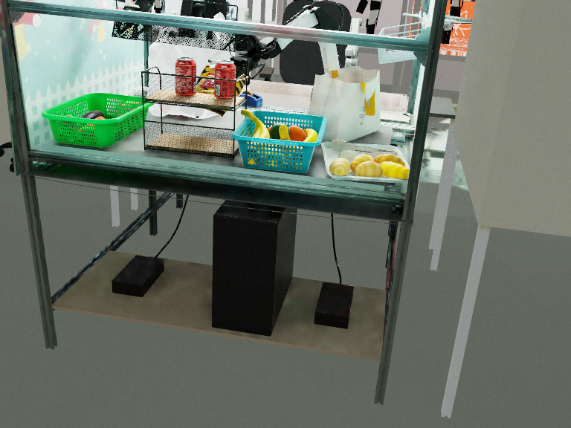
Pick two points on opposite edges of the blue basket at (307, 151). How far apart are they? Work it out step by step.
Physical size ~ 25.2 cm
Opposite edges: (231, 136), (318, 145)
Size in pixels = sqrt((318 - 231)**2 + (145 - 136)**2) = 87 px
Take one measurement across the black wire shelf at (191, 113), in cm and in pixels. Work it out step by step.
Physical size ~ 24.5 cm
Opposite edges: (188, 153), (195, 76)
Size in pixels = sqrt((195 - 188)**2 + (153 - 76)**2) = 77 px
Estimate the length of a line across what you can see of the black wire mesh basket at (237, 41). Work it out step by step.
Physical size ~ 39.2 cm
Opposite edges: (112, 30), (248, 44)
Size in pixels = sqrt((248 - 112)**2 + (44 - 30)**2) = 137 px
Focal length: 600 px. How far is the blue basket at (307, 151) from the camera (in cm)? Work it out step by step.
Depth = focal length * physical size / size in pixels = 600 * 25.2 / 87 = 173.8 cm
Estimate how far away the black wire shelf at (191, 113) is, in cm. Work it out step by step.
Depth = focal length * physical size / size in pixels = 600 * 24.5 / 77 = 190.9 cm
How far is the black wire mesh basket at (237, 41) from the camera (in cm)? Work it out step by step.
Depth = focal length * physical size / size in pixels = 600 * 39.2 / 137 = 171.7 cm
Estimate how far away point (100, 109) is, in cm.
220.6
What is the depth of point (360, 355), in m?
1.981
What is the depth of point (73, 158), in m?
1.882
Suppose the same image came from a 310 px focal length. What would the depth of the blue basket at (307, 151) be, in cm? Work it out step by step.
Depth = focal length * physical size / size in pixels = 310 * 25.2 / 87 = 89.8 cm
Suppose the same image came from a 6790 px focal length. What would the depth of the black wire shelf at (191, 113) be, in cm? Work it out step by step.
Depth = focal length * physical size / size in pixels = 6790 * 24.5 / 77 = 2160.5 cm
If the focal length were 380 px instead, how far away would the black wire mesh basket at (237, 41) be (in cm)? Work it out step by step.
Depth = focal length * physical size / size in pixels = 380 * 39.2 / 137 = 108.7 cm
